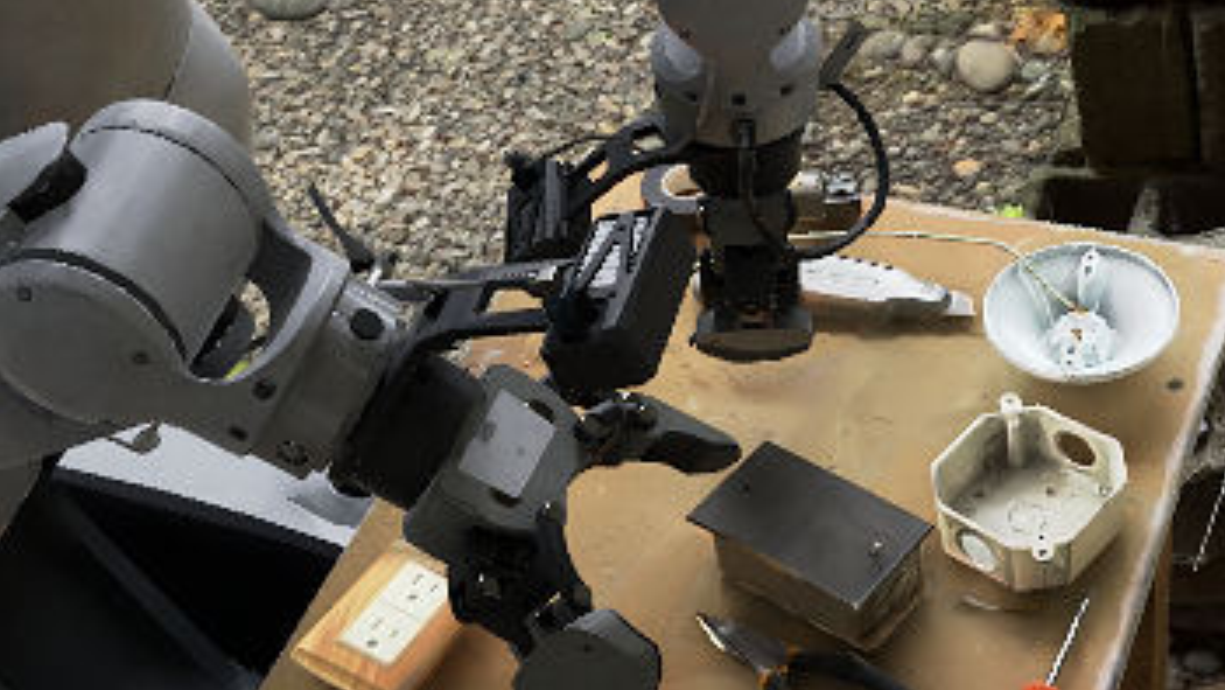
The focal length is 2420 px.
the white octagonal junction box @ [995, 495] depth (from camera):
1.3 metres
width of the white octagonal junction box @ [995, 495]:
0.1 metres
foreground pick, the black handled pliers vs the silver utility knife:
the black handled pliers
